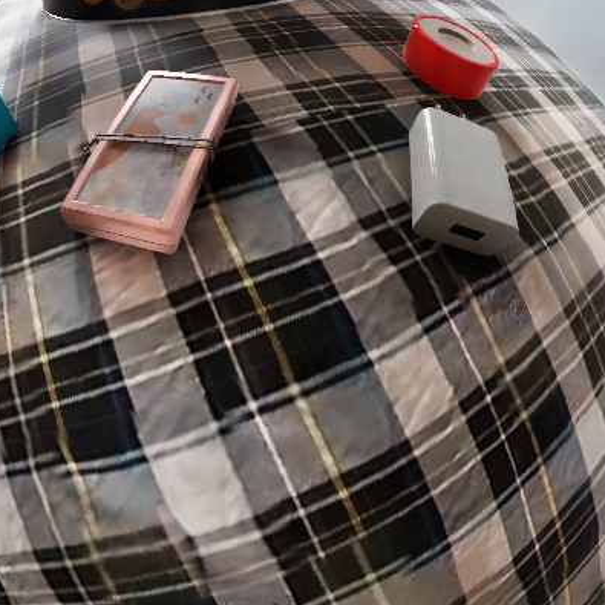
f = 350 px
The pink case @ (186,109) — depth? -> From where the picture was taken, the pink case @ (186,109) is about 106mm away.
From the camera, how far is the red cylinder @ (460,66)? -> The red cylinder @ (460,66) has a depth from the camera of 135mm.
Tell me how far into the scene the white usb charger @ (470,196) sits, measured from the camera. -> The distance between the lens and the white usb charger @ (470,196) is 102mm.
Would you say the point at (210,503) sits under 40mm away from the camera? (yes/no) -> No.
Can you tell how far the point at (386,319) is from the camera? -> The distance between the lens and the point at (386,319) is 108mm.
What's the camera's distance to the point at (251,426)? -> The camera sees the point at (251,426) at a depth of 91mm.
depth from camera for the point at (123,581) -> The distance between the lens and the point at (123,581) is 69mm.
